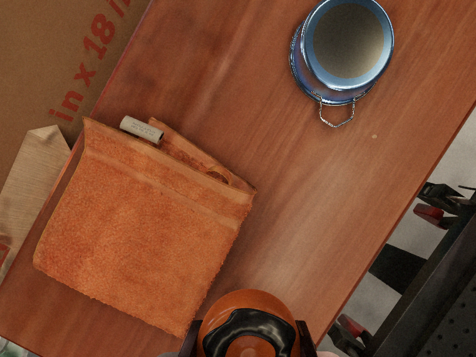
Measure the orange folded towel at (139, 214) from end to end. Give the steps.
Actual size ~ 18.5 cm
Endpoints: (98, 299), (180, 134)
Apparent size = sqrt((180 - 98)**2 + (299 - 134)**2) = 184 px
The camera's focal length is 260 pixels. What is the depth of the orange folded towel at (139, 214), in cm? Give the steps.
Distance = focal length * actual size / apparent size = 260 * 18.5 / 184 = 26.1 cm
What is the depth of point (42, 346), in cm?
29.6
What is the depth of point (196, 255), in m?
0.247
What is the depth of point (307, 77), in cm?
24.9
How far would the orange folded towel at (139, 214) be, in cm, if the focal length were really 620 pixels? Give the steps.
Distance = focal length * actual size / apparent size = 620 * 18.5 / 184 = 62.3 cm
